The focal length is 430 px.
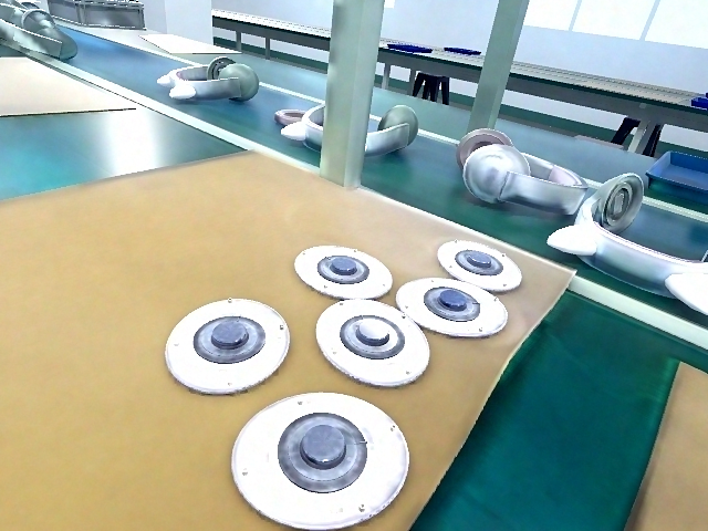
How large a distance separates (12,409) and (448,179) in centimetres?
63.9

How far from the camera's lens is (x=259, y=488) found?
22.1cm

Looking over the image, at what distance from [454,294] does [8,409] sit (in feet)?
1.054

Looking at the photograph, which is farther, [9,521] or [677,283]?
[677,283]

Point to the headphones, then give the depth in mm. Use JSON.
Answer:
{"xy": [611, 198], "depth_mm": 575}

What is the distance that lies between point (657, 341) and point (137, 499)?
42.3cm

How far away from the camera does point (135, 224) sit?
0.449 metres

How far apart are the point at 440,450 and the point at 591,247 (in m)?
0.350

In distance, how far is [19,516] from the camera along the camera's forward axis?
20.1 cm

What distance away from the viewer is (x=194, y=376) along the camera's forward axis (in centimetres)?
27.9

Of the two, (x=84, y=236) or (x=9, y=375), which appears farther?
(x=84, y=236)

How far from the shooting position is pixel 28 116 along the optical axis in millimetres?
741

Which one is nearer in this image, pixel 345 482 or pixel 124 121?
pixel 345 482

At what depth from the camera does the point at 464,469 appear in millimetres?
255

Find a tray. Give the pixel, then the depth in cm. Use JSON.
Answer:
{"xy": [672, 173], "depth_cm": 93.2}

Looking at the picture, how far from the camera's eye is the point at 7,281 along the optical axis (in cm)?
34.5

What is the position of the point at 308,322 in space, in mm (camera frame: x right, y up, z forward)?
(-37, -45, 344)

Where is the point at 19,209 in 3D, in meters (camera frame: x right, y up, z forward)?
(-0.346, 0.058, 0.447)

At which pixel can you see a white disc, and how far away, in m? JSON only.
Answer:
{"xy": [320, 440], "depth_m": 0.240}

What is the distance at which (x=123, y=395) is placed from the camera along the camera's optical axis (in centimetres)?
26.5
